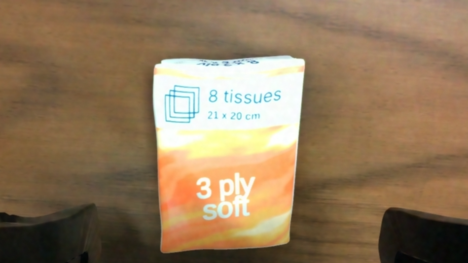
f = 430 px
### Sideways distance, fingertips to the surface at 312,45? Answer in cm. Leave out the unit. Positive means right.
2.8

### If I want the fingers aimed exactly at the surface at 8,144, how do I shift them without going forward? Answer in cm. Leave out the unit. Use signs: + is right and up.
[-9.4, 1.0]

### What's the approach distance from the fingertips to the surface at 312,45? Answer in cm. Leave out the unit.
4.9

### Tell me the end-effector-frame translation to the surface at 403,127. Answer in cm. Leave out the unit. Use signs: + is right and up and forward.
[6.9, 1.7, 5.5]

### tcp to the surface at 8,144 along the approach axis, how far
Answer in cm. Leave out the unit.
5.5

